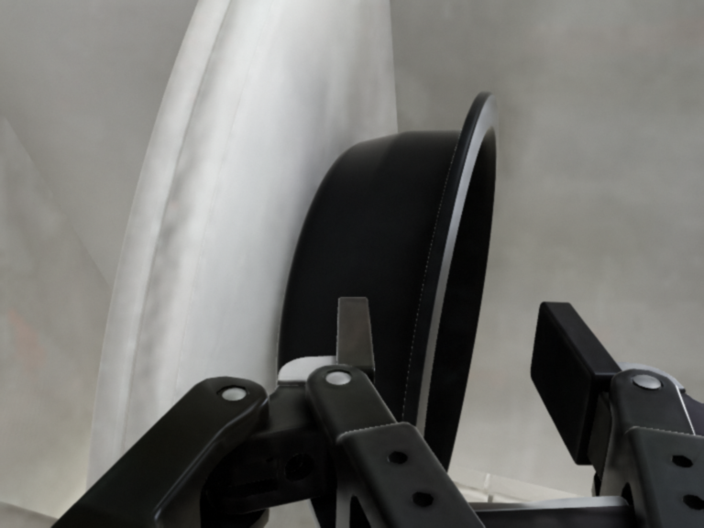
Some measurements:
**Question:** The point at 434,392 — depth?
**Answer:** 33.9 centimeters

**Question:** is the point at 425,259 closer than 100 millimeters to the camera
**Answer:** nope

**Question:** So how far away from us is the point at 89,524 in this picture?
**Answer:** 8.6 centimeters

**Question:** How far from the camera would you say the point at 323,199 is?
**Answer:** 23.4 centimeters

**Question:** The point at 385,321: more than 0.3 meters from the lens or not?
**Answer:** nope

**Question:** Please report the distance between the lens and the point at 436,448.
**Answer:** 31.7 centimeters

